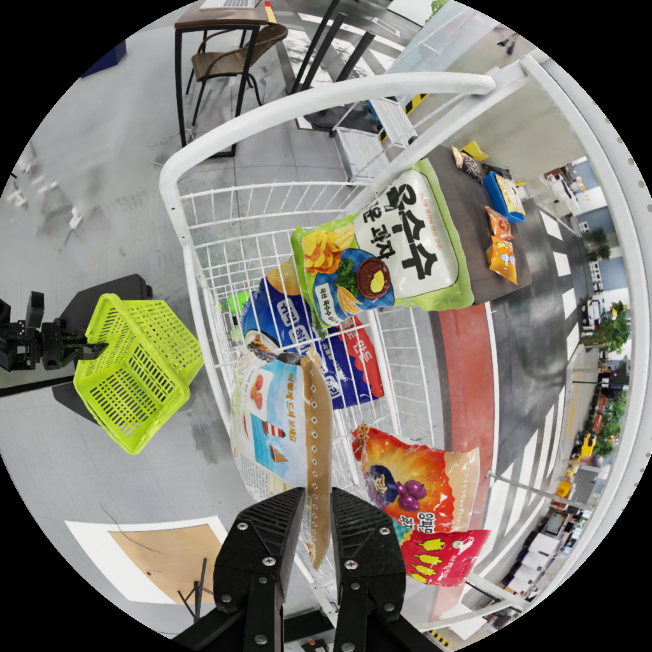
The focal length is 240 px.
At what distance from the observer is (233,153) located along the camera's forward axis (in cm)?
114.8

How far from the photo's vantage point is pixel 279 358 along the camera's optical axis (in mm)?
150

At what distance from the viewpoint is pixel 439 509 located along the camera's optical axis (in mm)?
218

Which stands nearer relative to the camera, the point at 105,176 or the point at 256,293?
the point at 256,293

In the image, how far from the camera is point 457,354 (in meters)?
1.72

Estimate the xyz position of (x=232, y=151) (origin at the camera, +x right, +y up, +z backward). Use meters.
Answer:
(-0.573, 1.063, -1.127)

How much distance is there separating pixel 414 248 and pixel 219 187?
1.37m

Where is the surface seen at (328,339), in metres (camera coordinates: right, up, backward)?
(0.004, -0.020, -0.350)

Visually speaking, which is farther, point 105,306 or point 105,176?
point 105,176

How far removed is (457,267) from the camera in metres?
0.21

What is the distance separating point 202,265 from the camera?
1.10m

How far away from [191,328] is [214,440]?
0.58m

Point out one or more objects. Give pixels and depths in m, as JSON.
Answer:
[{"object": "green basket", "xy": [180, 388], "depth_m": 0.352}, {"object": "white metal rack", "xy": [398, 124], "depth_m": 1.094}, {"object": "snack rack", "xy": [211, 142], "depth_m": 0.129}, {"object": "snack bag", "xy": [286, 442], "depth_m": 0.135}, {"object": "table", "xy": [239, 100], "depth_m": 0.760}, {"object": "chair", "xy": [225, 71], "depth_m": 0.769}]

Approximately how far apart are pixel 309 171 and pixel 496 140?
1.16 metres

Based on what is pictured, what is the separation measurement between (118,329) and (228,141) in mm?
511

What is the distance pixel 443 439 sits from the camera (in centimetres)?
162.6

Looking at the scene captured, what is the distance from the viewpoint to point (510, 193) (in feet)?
2.78
